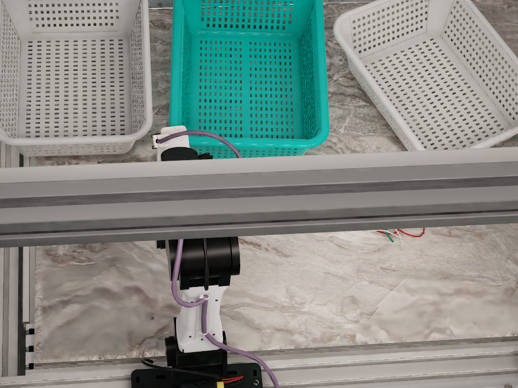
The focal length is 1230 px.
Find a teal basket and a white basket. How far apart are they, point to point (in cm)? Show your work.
Teal basket: pixel (299, 39), depth ~ 227.1 cm
White basket: pixel (19, 27), depth ~ 221.8 cm
Gap across the image ~ 50.6 cm
Depth gap = 227.1 - 221.8 = 5.3 cm
Distance = sqrt(gap across the image**2 + depth gap**2) = sqrt(50.6**2 + 5.3**2) = 50.9 cm
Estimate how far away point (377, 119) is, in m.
2.19
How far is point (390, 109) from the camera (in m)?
2.07
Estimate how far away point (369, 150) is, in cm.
215.8
